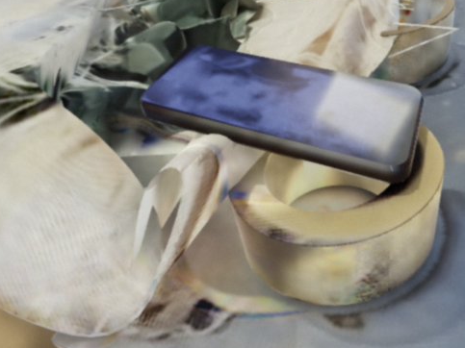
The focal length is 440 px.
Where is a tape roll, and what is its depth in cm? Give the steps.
Location: (304, 254)
Edge pixels: (241, 240), (438, 203)
Size in the image = sqrt((438 - 241)^2 + (240 - 203)^2) = 200 px
True size ≈ 9.7 cm
Distance = focal length * true size / size in the image = 440 * 9.7 / 200 = 21.3 cm
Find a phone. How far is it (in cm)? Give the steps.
Location: (352, 106)
Edge pixels: (159, 74), (417, 139)
Size in the image = sqrt((417 - 159)^2 + (139 - 74)^2) = 266 px
True size ≈ 15.1 cm
Distance = focal length * true size / size in the image = 440 * 15.1 / 266 = 25.0 cm
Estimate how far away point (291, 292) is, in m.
0.237
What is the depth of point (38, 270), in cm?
24.1
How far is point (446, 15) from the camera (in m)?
0.328
